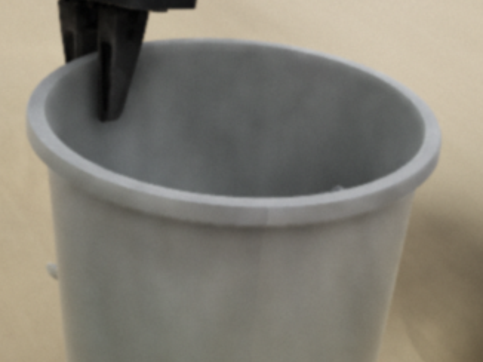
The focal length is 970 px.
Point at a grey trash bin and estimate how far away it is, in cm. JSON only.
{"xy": [211, 172], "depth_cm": 67.1}
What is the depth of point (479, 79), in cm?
140.0
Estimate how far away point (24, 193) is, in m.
0.949
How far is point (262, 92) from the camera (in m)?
0.656
